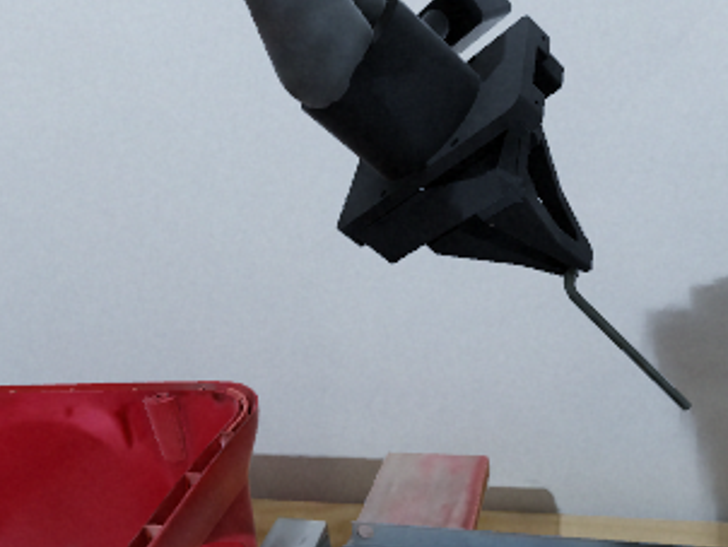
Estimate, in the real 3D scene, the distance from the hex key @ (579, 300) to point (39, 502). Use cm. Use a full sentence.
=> Going straight from the hex key @ (579, 300) to point (39, 502) covers 61.9 cm.
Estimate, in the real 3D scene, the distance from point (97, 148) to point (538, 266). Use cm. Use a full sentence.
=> Going straight from point (97, 148) to point (538, 266) covers 66.8 cm.
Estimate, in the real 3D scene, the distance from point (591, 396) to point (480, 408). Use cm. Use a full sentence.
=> Going straight from point (591, 396) to point (480, 408) covers 12.0 cm.
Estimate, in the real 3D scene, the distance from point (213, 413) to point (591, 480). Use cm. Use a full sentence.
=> Going straight from point (213, 413) to point (591, 480) covers 43.4 cm.
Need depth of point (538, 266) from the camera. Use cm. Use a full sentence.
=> Point (538, 266) is at a depth of 33.8 cm.
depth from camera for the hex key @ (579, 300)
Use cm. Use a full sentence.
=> Relative to the camera, the hex key @ (579, 300) sits at a depth of 33.3 cm.
